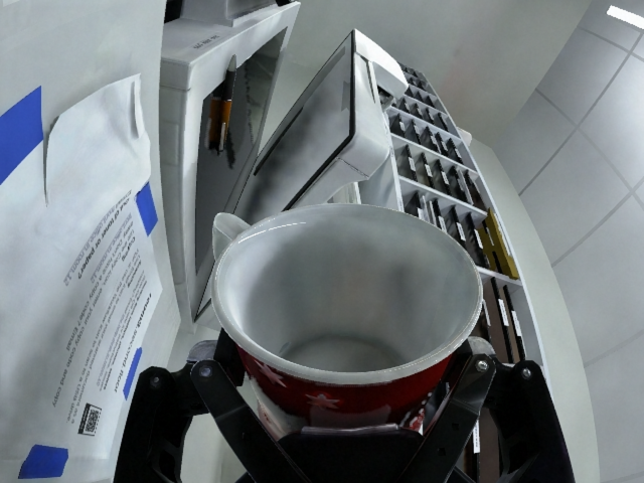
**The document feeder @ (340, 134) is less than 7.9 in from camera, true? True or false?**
False.

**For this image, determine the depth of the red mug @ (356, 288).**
15.9 cm.

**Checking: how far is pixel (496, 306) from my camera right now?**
62.7 cm.

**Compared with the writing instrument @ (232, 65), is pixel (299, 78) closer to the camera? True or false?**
False.

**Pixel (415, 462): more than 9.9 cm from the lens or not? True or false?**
False.

